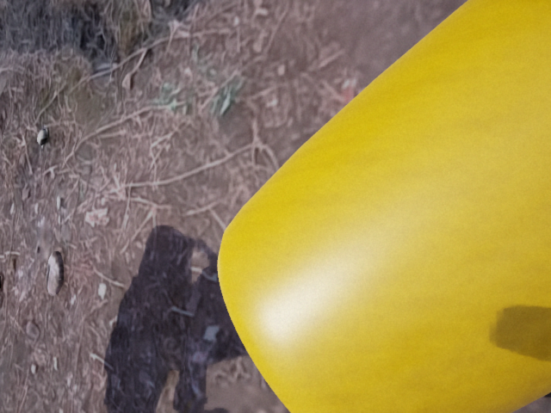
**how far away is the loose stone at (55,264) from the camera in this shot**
59.7 centimetres

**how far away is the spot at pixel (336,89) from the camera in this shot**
37.6 centimetres

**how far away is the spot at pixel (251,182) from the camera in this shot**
42.4 centimetres

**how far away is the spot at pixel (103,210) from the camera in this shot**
54.5 centimetres

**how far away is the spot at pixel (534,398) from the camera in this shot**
18.4 centimetres

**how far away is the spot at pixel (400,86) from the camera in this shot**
18.2 centimetres

